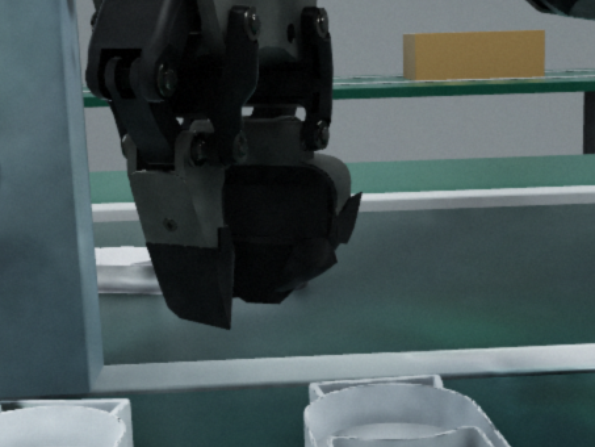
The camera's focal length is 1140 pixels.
Operator: Camera distance of point [550, 171]? [inches] Roughly is fine.
Robot: Approximately 47 in.
Operator: Of the grey metal post at [41, 140] and point [565, 203], which has the smaller depth?
Robot: The grey metal post at [41, 140].
Operator: Give me the range from the camera to point [154, 40]. [inches] Roughly is fine.
Robot: Approximately 11 in.
